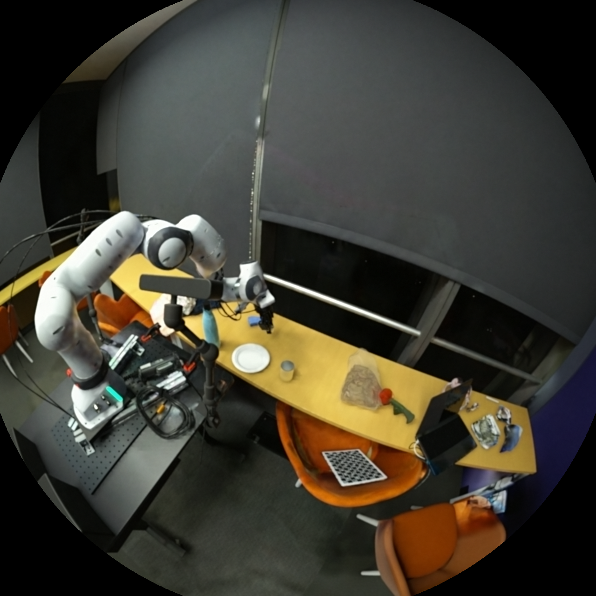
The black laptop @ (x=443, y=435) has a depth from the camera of 674 mm.
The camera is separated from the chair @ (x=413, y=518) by 556 mm.
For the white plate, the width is 172 mm.
